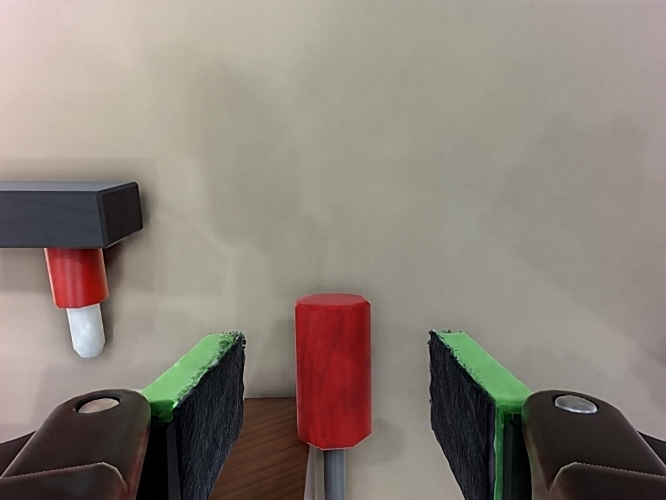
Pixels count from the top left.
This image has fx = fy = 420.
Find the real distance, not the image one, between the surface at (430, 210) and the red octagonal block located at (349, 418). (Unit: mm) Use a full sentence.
The distance from the surface at (430, 210) to the red octagonal block located at (349, 418) is 70 mm.
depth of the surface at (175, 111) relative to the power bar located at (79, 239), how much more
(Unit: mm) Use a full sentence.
The extra depth of the surface at (175, 111) over the power bar located at (79, 239) is 21 mm.
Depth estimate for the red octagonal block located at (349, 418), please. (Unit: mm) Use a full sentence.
The camera is separated from the red octagonal block located at (349, 418) by 108 mm.
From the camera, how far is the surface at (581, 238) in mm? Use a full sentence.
Along the camera's viewing axis, the surface at (581, 238) is 140 mm out.
